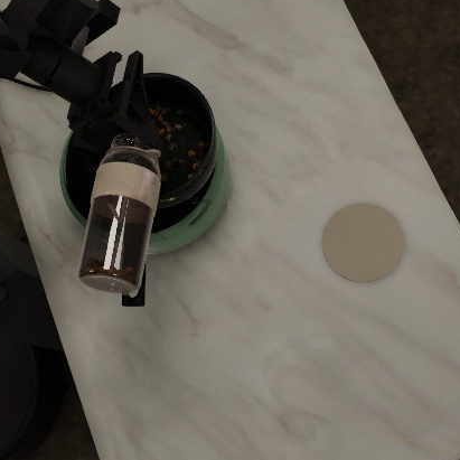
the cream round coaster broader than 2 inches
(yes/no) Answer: Yes
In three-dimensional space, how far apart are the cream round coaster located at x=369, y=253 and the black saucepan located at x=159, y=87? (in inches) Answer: 15.9
